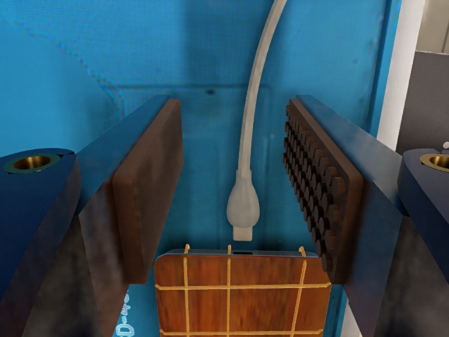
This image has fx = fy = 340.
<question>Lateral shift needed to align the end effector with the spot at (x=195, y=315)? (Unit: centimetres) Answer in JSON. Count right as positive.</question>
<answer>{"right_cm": -1.6}</answer>
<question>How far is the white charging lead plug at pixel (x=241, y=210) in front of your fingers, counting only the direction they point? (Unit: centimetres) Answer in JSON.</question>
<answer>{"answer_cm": 2.3}</answer>
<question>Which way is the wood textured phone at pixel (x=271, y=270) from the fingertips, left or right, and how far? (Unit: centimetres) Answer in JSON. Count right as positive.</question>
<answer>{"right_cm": 1.7}</answer>
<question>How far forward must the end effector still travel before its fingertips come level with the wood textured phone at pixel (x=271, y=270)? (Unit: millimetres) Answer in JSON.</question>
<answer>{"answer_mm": 18}</answer>
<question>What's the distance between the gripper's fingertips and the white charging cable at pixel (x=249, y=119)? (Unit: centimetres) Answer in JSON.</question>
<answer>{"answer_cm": 2.7}</answer>
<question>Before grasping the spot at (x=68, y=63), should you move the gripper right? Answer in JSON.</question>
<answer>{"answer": false}</answer>
